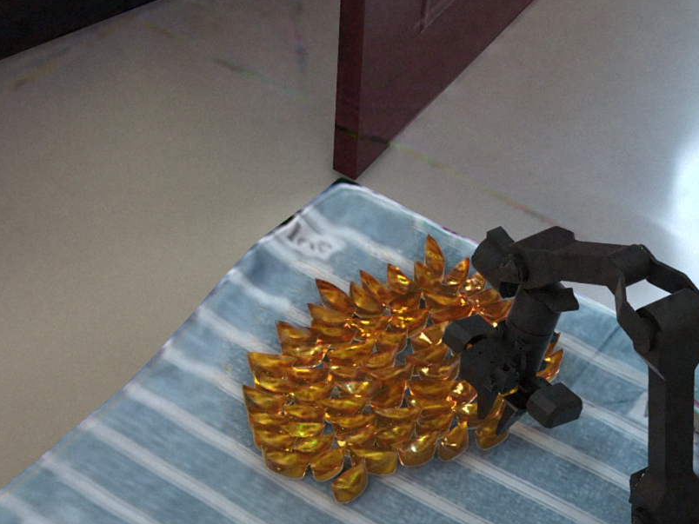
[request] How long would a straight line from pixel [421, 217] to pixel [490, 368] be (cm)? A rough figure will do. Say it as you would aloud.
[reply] Forty-four centimetres.
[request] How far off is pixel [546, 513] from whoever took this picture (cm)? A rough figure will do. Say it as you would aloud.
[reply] Two hundred ninety-six centimetres.
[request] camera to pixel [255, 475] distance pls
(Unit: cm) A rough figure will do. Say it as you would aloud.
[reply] Two hundred ninety-nine centimetres.
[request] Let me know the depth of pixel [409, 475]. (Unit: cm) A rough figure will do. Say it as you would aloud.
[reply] Two hundred ninety-nine centimetres.
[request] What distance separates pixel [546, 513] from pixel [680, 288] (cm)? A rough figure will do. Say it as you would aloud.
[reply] Thirty-nine centimetres.
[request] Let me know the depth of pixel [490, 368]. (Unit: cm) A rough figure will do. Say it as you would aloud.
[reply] Two hundred ninety centimetres.
